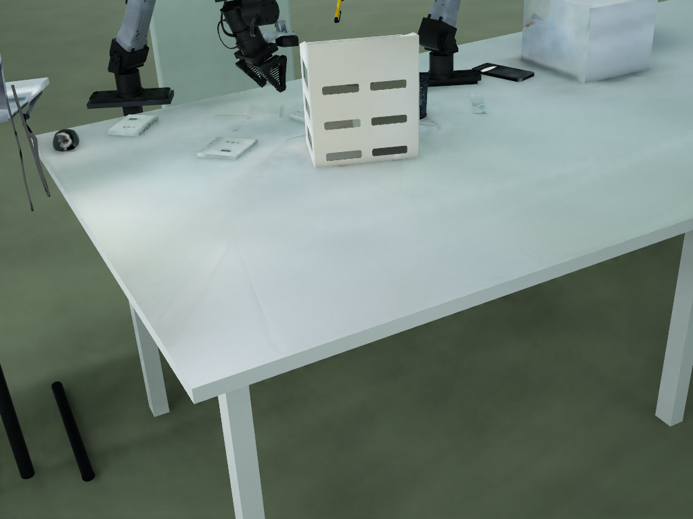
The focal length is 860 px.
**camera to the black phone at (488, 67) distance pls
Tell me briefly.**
Around 2.30 m.

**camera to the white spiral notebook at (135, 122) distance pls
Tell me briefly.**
Around 2.03 m.

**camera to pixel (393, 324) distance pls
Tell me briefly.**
Around 1.26 m.

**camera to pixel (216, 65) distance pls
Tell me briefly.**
Around 2.70 m.

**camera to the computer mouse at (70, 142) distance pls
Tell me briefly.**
Around 1.91 m.

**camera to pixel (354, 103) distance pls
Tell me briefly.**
Around 1.72 m.

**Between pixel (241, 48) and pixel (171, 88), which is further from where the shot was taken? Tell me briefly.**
Pixel (171, 88).

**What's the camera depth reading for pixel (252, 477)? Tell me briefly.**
It's 1.48 m away.

